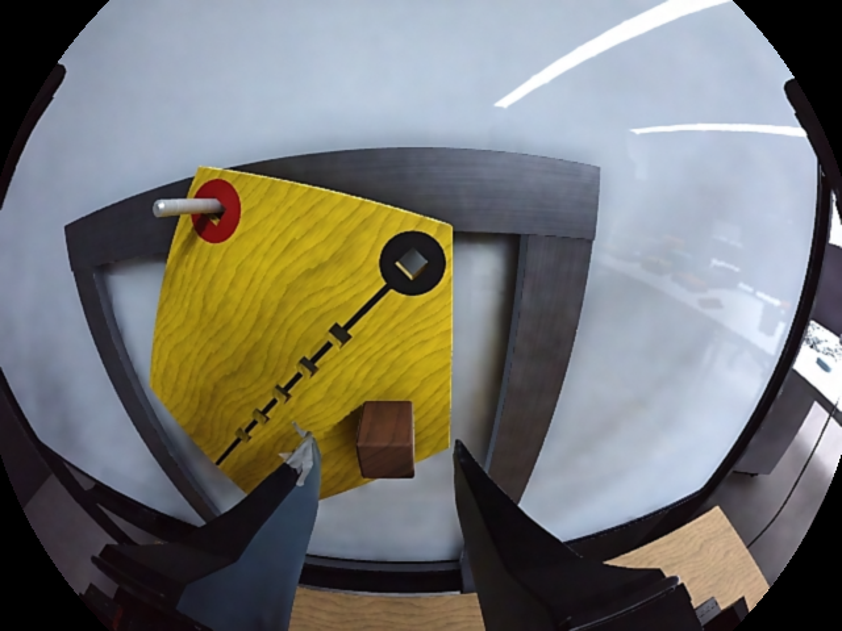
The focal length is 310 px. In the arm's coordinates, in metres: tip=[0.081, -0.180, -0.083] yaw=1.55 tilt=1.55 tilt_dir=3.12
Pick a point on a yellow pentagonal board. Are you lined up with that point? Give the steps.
Yellow pentagonal board: pixel (272, 270)
Where the gripper would land, going straight down: (385, 474)
Gap right in the image ≈ -0.037 m
Gap up in the image ≈ 0.024 m
Image right, in the arm's axes = (cos(yaw), sin(yaw)) = (cos(1.55), sin(1.55)) = (0.021, 1.000)
Image up, in the arm's axes = (-sin(yaw), cos(yaw)) = (-1.000, 0.021)
Move = gap right * image right + gap up * image up = -0.037 * (0.021, 1.000) + 0.024 * (-1.000, 0.021) = (-0.025, -0.036) m
Goal = tip + move = (0.081, -0.180) + (-0.025, -0.036) = (0.056, -0.216) m
Length of the move = sqrt((-0.025)^2 + (-0.036)^2) = 0.044 m
Lined up (within 0.02 m)? 0.044 >= 0.02, so no
